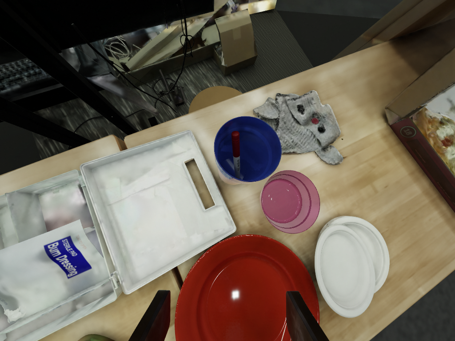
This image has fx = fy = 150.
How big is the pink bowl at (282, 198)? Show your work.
Physical size: about 12.1 cm
Opposite edges: (276, 173), (304, 230)
Apparent size = sqrt((304 - 276)^2 + (230 - 173)^2) = 64 px
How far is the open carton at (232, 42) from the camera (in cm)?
132.5
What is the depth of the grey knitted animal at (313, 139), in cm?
37.2
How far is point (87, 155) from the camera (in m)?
0.310
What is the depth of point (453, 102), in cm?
43.8
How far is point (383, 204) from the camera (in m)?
0.360
